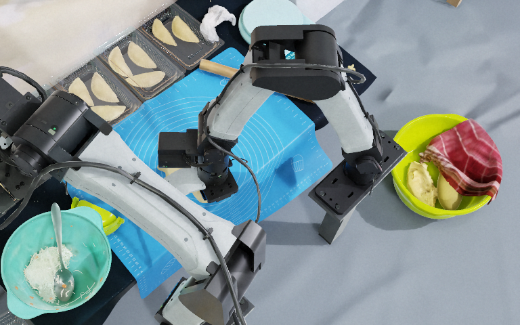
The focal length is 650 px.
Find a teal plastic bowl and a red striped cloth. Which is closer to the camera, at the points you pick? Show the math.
Teal plastic bowl: pixel (93, 255), depth ≈ 124.0 cm
Red striped cloth: pixel (474, 160), depth ≈ 159.2 cm
Depths: 124.0 < 159.2
Answer: teal plastic bowl
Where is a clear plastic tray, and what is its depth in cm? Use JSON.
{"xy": [137, 66], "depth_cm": 144.5}
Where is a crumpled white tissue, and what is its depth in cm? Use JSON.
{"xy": [208, 19], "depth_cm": 152.7}
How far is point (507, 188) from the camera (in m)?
1.645
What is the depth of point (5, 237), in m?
1.261
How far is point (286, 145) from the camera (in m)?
1.409
